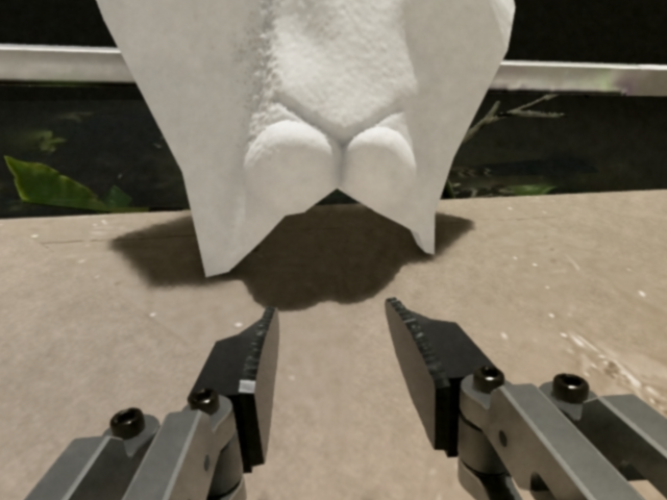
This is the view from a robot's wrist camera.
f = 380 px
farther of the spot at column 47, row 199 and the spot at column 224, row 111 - the spot at column 47, row 199
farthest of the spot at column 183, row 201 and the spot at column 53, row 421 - the spot at column 183, row 201
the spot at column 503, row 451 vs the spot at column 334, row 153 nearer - the spot at column 503, row 451
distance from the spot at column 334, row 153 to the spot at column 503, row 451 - 0.195 m
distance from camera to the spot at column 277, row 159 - 0.221 m
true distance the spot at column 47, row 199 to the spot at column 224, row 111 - 0.585 m
